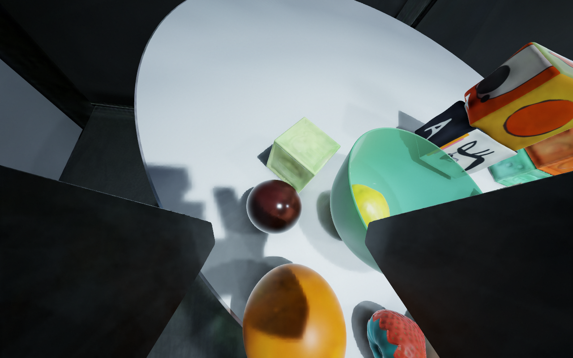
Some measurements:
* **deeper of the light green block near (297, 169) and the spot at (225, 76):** The spot at (225, 76).
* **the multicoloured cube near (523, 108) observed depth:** 0.192 meters.
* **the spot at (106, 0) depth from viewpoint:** 0.580 meters.
